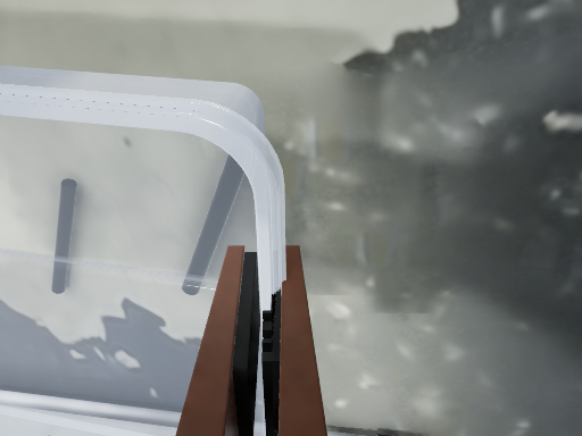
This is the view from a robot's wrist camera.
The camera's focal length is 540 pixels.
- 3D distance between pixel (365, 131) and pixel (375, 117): 0.7 cm
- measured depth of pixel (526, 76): 17.4 cm
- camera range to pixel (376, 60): 18.1 cm
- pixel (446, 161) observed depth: 19.8 cm
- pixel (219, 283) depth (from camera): 12.1 cm
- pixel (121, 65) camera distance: 20.4 cm
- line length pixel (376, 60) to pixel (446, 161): 4.6 cm
